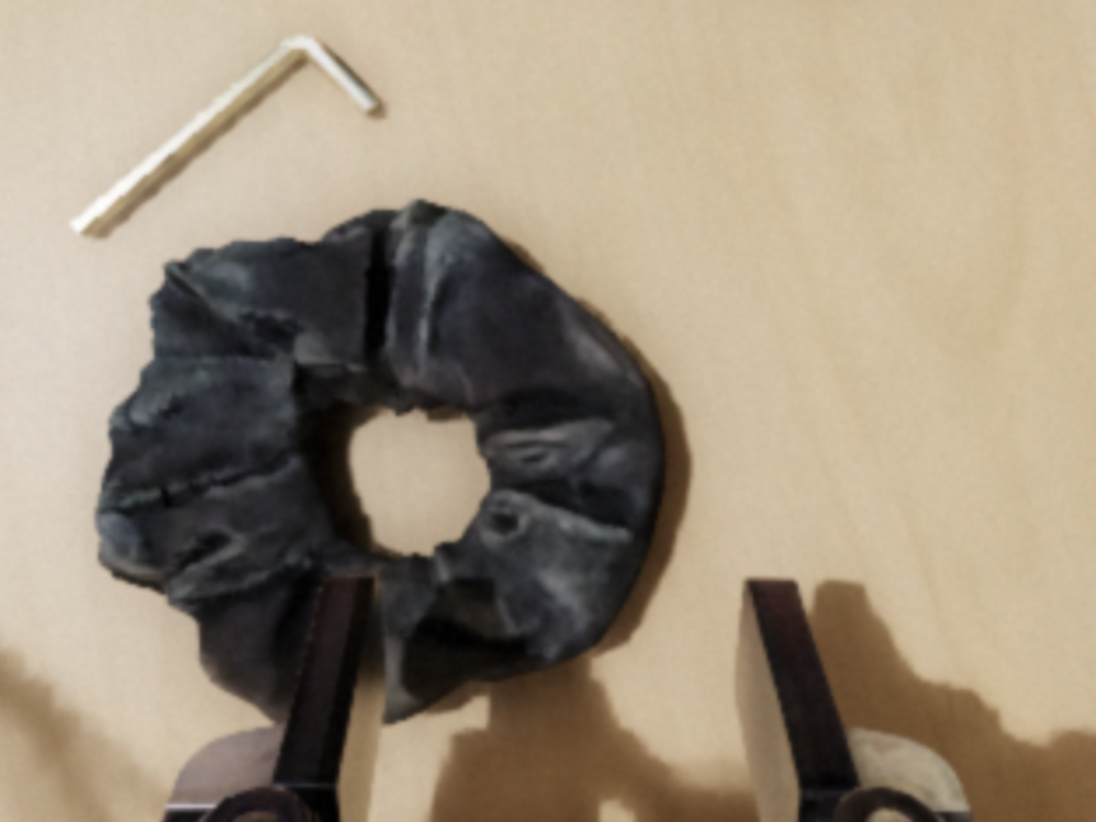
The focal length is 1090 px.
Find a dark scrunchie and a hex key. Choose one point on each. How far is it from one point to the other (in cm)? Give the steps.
Dark scrunchie: pixel (383, 292), depth ≈ 19.1 cm
Hex key: pixel (82, 225), depth ≈ 20.5 cm
Offset across the image ≈ 6.0 cm
Depth offset = 20.5 - 19.1 = 1.4 cm
Distance = √(offset across the image² + depth offset²) = √(6.0² + 1.4²) = 6.2 cm
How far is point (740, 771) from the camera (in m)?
0.200
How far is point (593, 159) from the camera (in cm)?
21.2
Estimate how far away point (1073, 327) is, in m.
0.209
